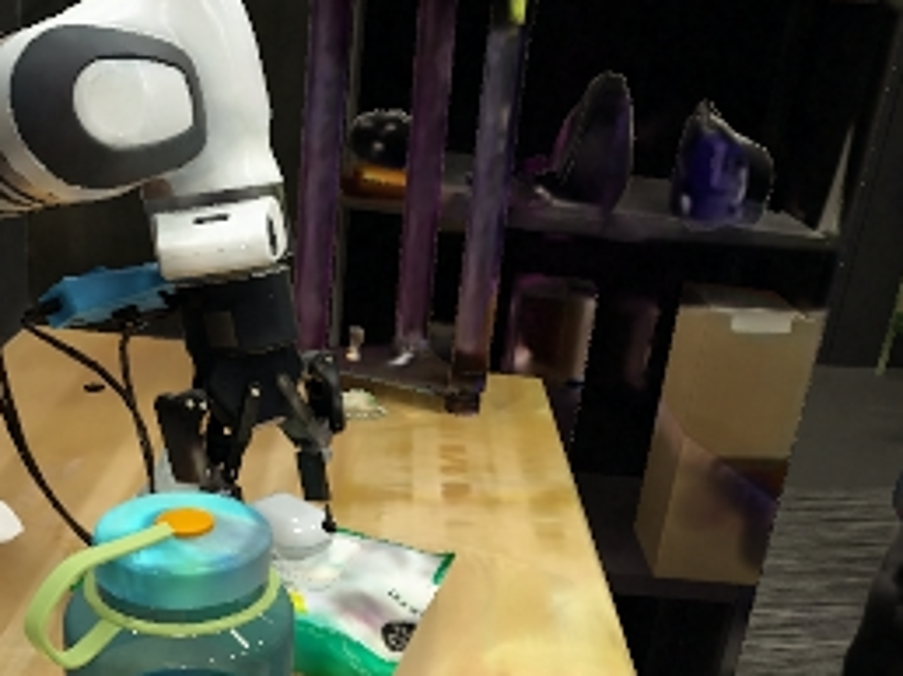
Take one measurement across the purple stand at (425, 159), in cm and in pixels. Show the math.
Real span ≈ 22.1 cm
Opposite edges: (301, 143), (510, 171)
Apparent span = √((510 − 301)² + (171 − 143)²) = 211 px
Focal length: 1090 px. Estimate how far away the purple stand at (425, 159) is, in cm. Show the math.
Distance = focal length × real span / apparent span = 1090 × 22.1 / 211 = 114.2 cm
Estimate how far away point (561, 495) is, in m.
1.03
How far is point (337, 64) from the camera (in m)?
1.09
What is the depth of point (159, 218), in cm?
65.7
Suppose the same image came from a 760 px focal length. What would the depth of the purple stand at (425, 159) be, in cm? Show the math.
Distance = focal length × real span / apparent span = 760 × 22.1 / 211 = 79.6 cm
